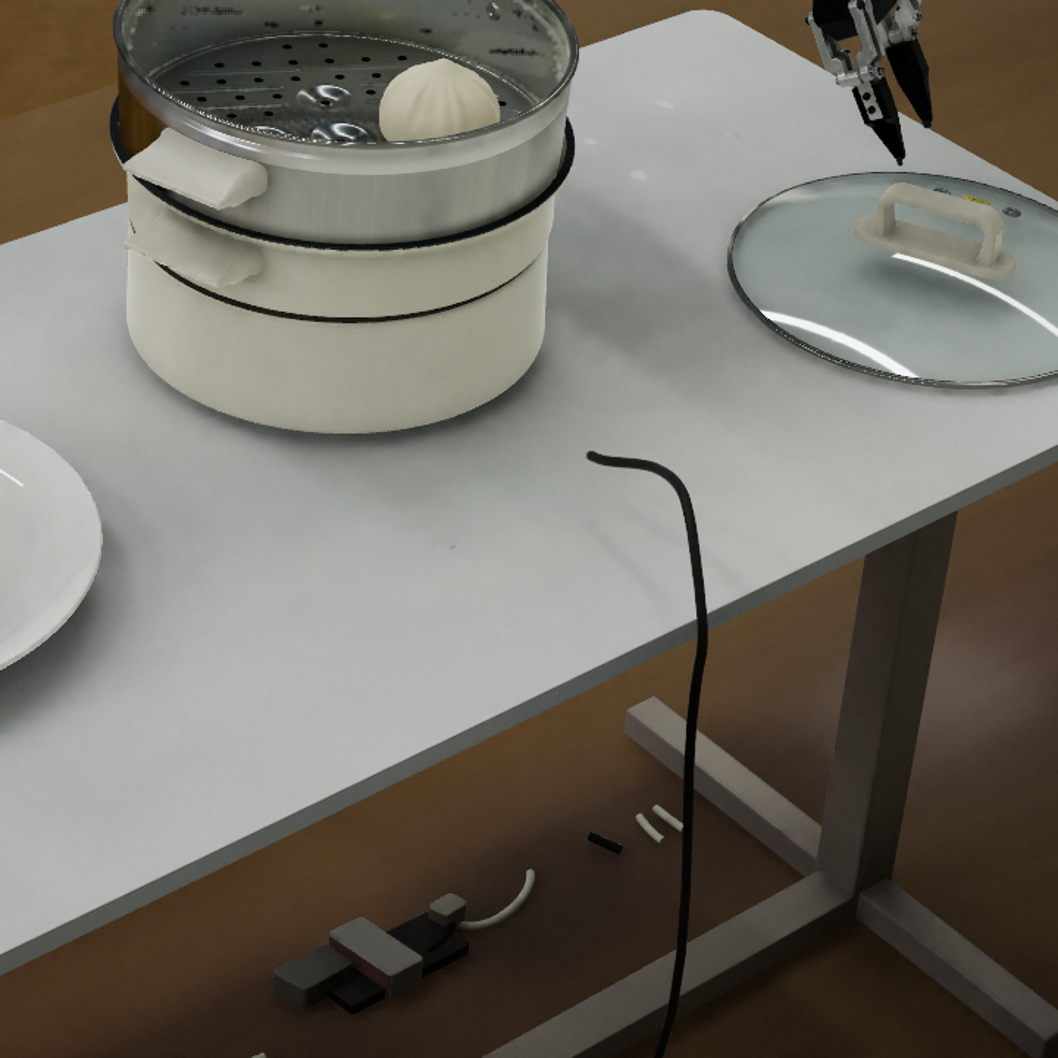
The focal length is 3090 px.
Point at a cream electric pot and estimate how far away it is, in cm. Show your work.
Location: (234, 378)
Endpoints: (133, 344), (543, 334)
Size in pixels = sqrt((543 - 133)^2 + (344 - 334)^2) = 410 px
True size: about 26.8 cm
Distance = focal length * true size / size in pixels = 3090 * 26.8 / 410 = 202.0 cm
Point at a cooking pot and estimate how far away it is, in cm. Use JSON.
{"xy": [375, 276], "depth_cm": 190.2}
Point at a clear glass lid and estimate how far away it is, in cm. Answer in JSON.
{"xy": [1048, 304], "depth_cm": 212.3}
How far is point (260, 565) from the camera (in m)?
1.864
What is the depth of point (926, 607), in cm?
253.0
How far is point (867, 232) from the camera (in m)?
2.161
